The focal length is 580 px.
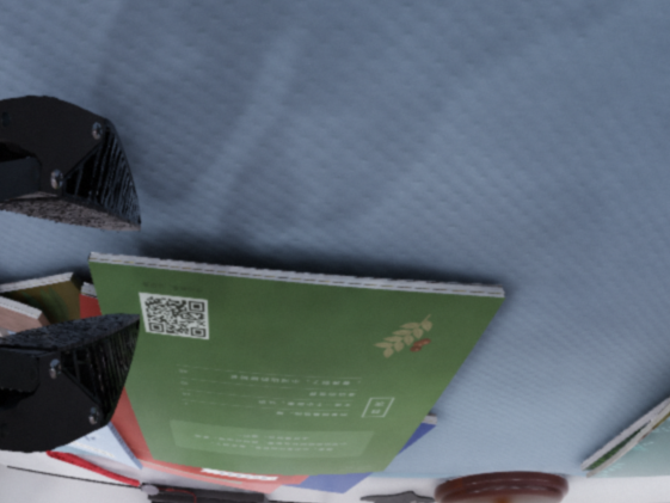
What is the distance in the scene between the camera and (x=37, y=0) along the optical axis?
13.7 cm

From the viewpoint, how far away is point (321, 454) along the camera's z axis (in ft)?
1.141

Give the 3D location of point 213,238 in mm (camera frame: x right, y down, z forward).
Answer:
(-48, -5, 222)

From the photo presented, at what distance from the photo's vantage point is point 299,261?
0.231 m

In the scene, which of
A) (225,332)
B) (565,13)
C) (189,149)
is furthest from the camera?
(225,332)

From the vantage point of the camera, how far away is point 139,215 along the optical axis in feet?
0.622

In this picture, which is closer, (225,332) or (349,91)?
(349,91)

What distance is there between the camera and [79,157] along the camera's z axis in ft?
0.448

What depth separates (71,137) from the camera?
0.432ft

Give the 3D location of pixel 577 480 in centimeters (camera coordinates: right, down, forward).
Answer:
(24.5, 22.5, 50.9)

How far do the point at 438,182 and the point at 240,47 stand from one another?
78 millimetres

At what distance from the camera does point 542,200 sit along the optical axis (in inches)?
7.52

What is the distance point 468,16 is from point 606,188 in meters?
0.082

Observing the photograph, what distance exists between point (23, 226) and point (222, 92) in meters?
0.120

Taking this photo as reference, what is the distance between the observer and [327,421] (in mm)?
305

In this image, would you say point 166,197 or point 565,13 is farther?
point 166,197

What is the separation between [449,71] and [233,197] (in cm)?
8.9

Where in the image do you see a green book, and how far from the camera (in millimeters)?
(234,409), 292 millimeters
